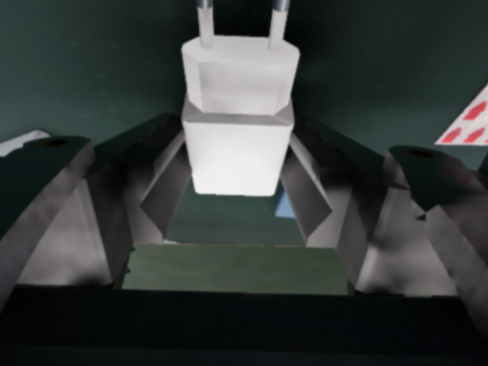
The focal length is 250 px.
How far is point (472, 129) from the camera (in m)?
0.12
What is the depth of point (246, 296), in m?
0.02
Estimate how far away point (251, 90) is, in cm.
7.7
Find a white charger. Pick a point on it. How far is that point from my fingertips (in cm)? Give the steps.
Where the fingertips would meet: at (236, 142), depth ≈ 10.8 cm
White charger: at (257, 78), depth ≈ 7.4 cm
Ahead = object depth − fingertip depth = 7.4 − 10.8 = -3.4 cm
Right of the fingertips ≈ 0.6 cm
Down from the fingertips ≈ -1.2 cm
Straight-line distance = √(ahead² + right² + down²) = √((-3.4)² + 0.6² + (-1.2)²) = 3.7 cm
